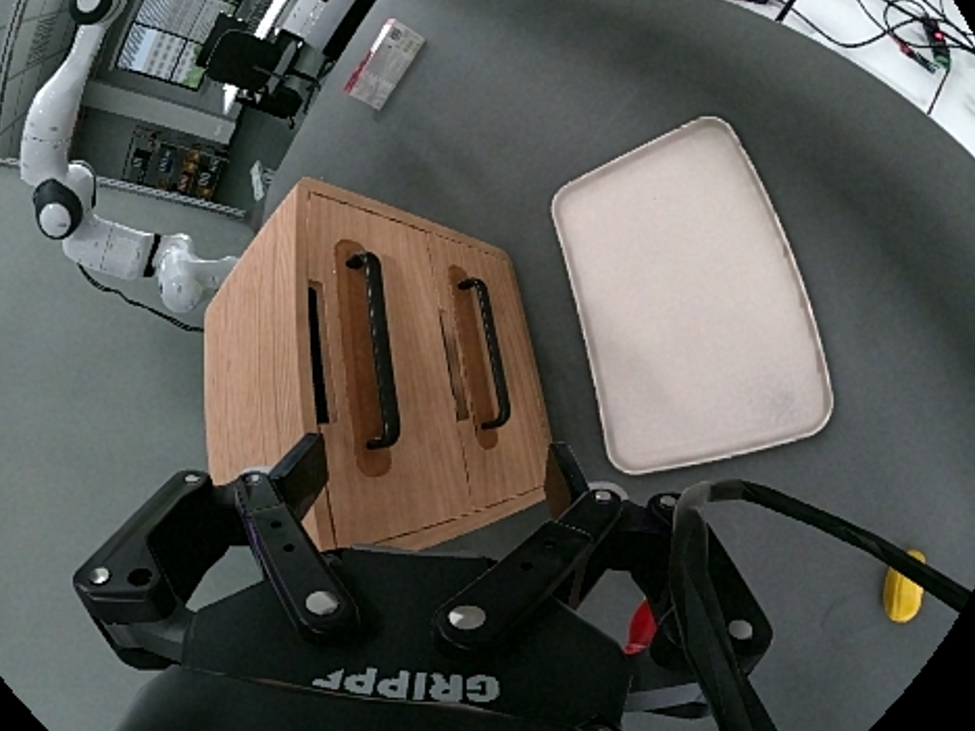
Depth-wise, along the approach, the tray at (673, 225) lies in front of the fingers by 28.6 centimetres.
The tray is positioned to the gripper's right.
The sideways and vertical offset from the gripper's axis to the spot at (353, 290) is 8.8 centimetres to the left and 4.9 centimetres up.
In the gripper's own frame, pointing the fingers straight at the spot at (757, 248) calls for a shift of 32.6 centimetres to the right and 9.8 centimetres up.
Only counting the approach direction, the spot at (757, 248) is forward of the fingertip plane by 21.3 centimetres.
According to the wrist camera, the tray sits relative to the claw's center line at 12.1 centimetres up.
